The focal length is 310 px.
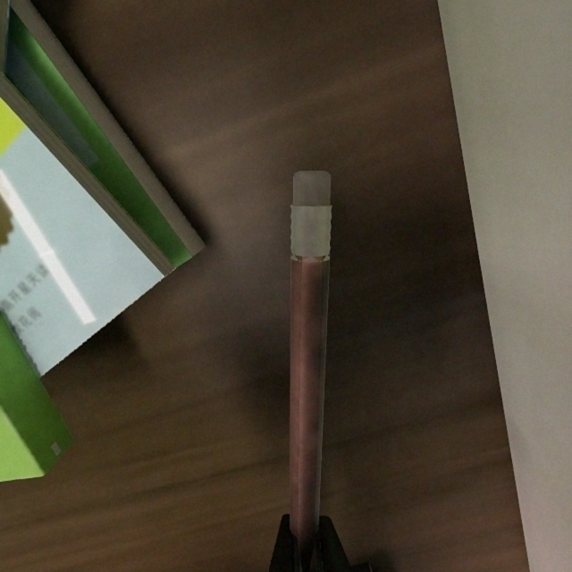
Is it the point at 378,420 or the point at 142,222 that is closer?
the point at 142,222

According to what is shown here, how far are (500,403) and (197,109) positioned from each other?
0.618ft

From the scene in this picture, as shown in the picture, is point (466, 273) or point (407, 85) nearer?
point (407, 85)

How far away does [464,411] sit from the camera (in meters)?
0.153

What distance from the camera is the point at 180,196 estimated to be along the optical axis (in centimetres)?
12.1

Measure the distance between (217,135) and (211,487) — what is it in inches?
6.91

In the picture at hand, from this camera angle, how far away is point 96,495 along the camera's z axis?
170mm

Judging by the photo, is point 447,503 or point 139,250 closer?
point 139,250

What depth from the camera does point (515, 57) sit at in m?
0.081

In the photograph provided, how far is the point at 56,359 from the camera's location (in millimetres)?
94

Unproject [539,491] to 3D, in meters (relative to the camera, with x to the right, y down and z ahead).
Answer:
(0.123, 0.100, 0.150)

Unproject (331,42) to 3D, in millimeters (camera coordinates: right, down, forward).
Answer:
(16, -84, 106)

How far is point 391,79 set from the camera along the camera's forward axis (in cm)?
10.9

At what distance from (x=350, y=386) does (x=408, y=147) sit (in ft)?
0.351

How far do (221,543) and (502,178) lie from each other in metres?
0.233

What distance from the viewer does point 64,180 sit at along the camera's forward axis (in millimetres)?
76

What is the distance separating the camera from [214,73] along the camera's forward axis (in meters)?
0.109

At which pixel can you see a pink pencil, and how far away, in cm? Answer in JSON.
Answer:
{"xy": [305, 453], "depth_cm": 7.0}
